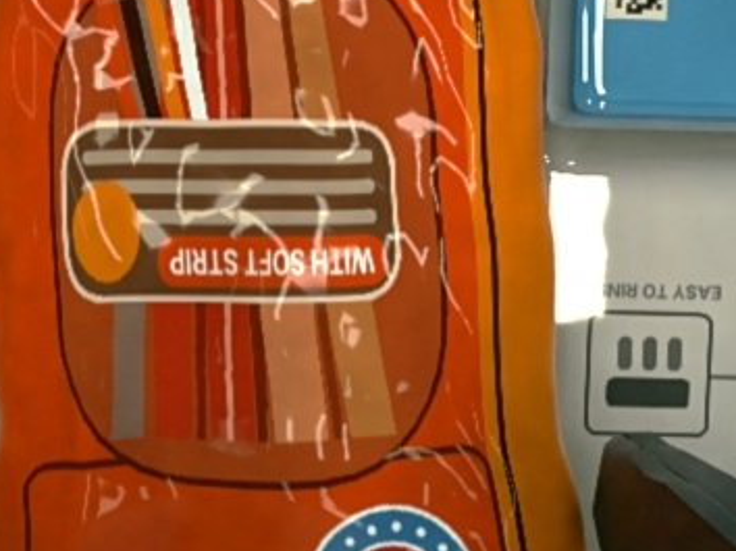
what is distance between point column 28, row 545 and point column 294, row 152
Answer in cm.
~5.1 cm

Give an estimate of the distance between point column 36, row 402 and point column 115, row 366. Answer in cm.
~1.0 cm

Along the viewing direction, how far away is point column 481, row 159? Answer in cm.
~14.0 cm

